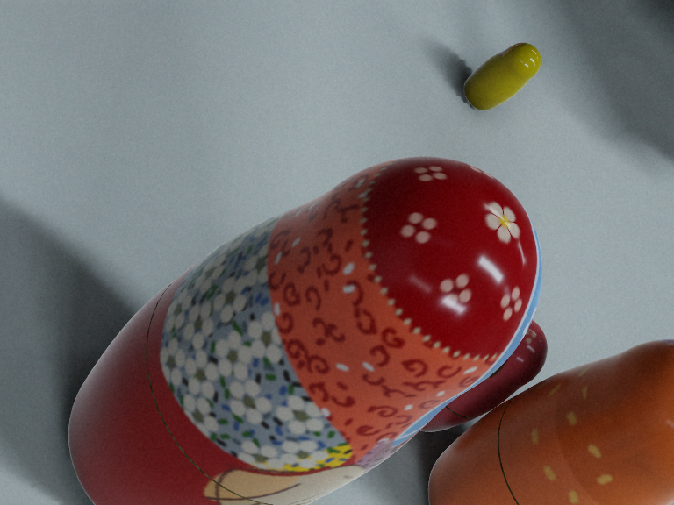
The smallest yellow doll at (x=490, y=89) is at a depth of 0.469 metres.
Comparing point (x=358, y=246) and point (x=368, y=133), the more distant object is point (x=368, y=133).
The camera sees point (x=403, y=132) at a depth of 0.454 metres.
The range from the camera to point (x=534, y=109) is 0.498 metres.
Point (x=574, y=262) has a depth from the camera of 0.476 metres.
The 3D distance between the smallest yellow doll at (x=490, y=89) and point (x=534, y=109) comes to 0.034 metres.
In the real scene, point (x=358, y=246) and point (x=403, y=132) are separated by 0.195 metres, point to point.
